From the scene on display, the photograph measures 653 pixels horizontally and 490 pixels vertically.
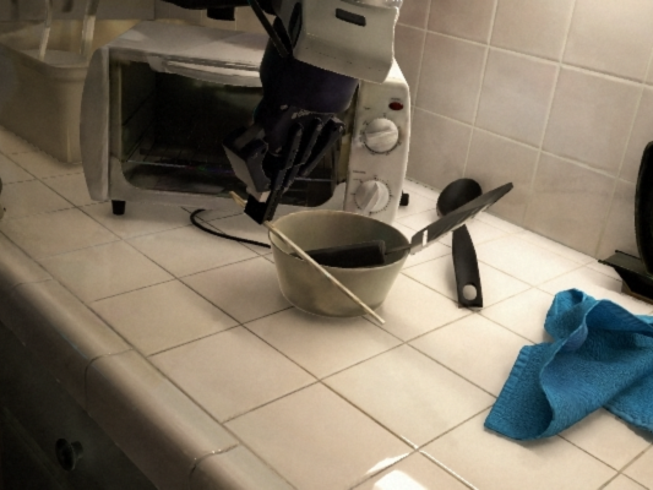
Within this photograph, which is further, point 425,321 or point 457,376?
point 425,321

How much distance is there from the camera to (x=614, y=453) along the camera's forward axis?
602 millimetres

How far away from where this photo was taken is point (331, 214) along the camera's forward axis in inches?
32.74

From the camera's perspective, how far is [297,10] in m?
0.50

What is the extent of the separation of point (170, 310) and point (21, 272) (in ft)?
0.54

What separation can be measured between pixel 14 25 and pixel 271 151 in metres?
0.86

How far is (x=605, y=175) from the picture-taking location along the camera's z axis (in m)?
0.93

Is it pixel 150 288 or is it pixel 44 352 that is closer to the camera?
pixel 44 352

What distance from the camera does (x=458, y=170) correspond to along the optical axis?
1096 mm

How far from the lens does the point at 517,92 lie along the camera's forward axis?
99.9 cm

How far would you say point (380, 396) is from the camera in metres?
0.64

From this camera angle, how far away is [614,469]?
1.918 feet

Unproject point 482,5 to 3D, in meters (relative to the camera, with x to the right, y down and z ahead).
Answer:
(0.208, -0.319, 1.012)

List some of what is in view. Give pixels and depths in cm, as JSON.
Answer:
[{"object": "black handled utensil", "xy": [355, 255], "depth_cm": 76.0}, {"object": "blue cloth", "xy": [632, 369], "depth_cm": 67.3}, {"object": "wooden chopstick", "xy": [337, 284], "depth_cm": 62.0}, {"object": "black serving spoon", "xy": [468, 268], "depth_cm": 83.7}]

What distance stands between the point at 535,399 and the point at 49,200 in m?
0.63

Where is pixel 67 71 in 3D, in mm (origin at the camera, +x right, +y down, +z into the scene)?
(-337, -226, 995)

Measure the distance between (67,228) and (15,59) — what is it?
0.32m

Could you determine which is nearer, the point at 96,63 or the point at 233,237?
the point at 96,63
